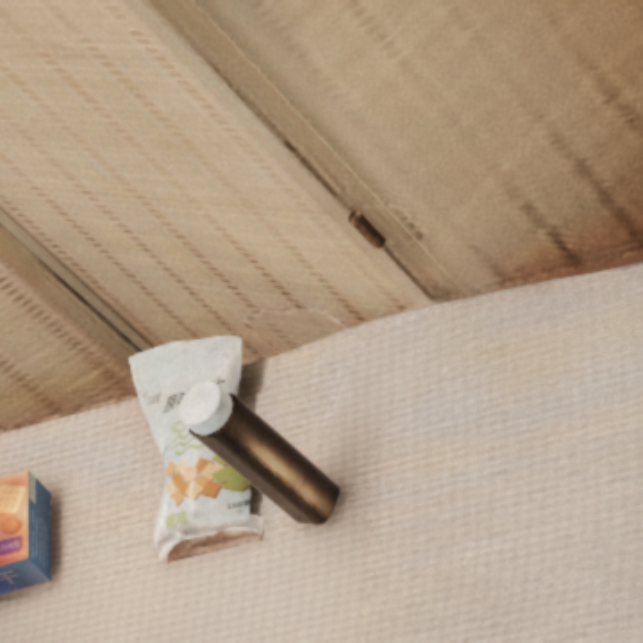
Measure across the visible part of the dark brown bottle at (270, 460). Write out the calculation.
Actual span: about 4.7 cm
Edge pixels: (250, 484), (287, 441)
Span in pixels = sqrt((287 - 250)^2 + (484 - 441)^2) = 57 px
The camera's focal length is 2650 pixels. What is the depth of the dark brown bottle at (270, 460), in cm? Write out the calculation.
Distance = focal length * actual span / span in pixels = 2650 * 4.7 / 57 = 218.5 cm
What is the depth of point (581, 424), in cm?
206.9
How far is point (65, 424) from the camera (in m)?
2.408
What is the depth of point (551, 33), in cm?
214.2
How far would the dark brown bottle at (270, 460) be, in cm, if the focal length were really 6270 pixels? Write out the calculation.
Distance = focal length * actual span / span in pixels = 6270 * 4.7 / 57 = 517.0 cm
